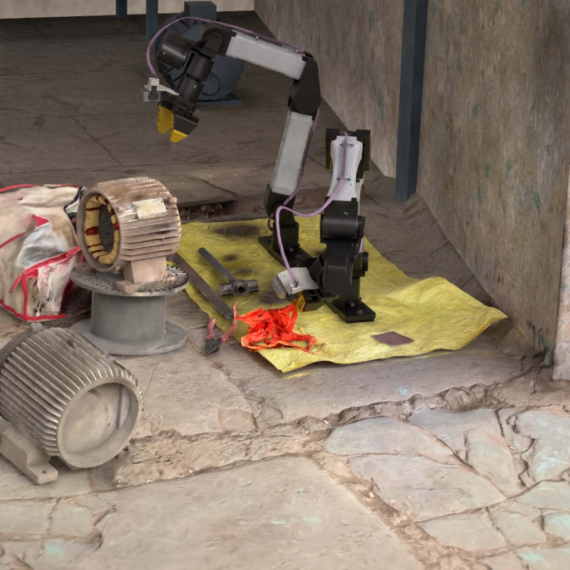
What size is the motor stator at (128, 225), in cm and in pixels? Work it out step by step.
Real size ≈ 23.6 cm
Opposite edges: (127, 292), (129, 178)
Apparent size = √((129 - 127)² + (292 - 178)²) = 114 px
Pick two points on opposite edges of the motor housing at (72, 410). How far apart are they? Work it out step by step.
Real size ≈ 25.4 cm
Opposite edges: (72, 330), (72, 469)
Apparent size = 469 - 330 = 139 px
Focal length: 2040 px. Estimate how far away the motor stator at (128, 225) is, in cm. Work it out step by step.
Distance from the camera = focal length · real size / apparent size = 2040 · 23.6 / 114 = 422.3 cm
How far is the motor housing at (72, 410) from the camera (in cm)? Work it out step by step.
Distance from the camera = focal length · real size / apparent size = 2040 · 25.4 / 139 = 372.8 cm
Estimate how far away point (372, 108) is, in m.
5.717
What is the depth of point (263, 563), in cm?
333.6
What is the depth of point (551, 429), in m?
3.865
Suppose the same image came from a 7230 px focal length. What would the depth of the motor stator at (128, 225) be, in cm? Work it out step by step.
Distance from the camera = focal length · real size / apparent size = 7230 · 23.6 / 114 = 1496.7 cm
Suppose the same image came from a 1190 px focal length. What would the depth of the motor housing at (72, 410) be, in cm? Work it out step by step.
Distance from the camera = focal length · real size / apparent size = 1190 · 25.4 / 139 = 217.5 cm
